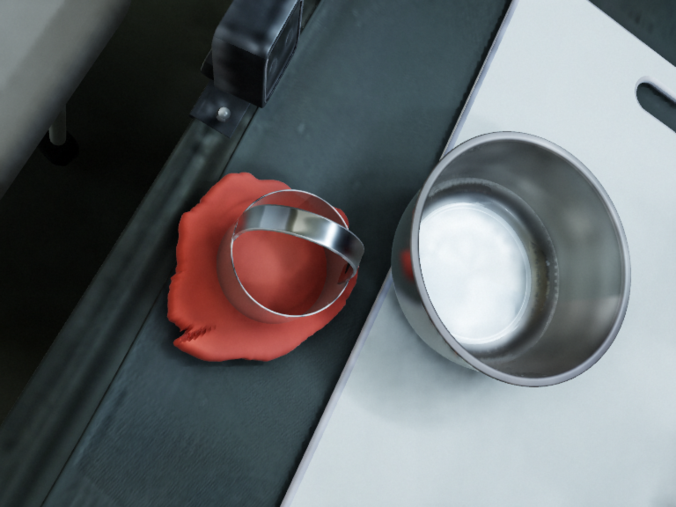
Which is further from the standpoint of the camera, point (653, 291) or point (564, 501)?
point (653, 291)

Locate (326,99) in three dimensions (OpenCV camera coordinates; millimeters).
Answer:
(-6, -82, 376)

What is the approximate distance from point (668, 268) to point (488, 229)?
12.7 centimetres

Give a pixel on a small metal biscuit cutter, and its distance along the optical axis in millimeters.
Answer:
(293, 215), 266 millimeters

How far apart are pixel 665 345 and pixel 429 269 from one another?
0.522 ft

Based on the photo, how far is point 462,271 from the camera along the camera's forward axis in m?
0.375

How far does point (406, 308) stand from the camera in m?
0.337

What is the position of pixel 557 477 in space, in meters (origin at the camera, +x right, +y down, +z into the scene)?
(0.116, 0.118, 0.375)

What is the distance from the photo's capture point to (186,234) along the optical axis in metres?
0.324

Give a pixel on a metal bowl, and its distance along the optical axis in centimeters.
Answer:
[536,310], 38.5 centimeters

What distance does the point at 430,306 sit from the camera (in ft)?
1.006

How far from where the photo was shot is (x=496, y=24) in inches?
16.76

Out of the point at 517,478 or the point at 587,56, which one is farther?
the point at 587,56

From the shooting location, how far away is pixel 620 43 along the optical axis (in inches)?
17.64

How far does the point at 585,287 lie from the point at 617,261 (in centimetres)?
2.3

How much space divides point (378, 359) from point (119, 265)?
5.18 inches

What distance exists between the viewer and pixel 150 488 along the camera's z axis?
31.1cm

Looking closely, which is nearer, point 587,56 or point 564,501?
point 564,501

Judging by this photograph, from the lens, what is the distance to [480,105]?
401mm
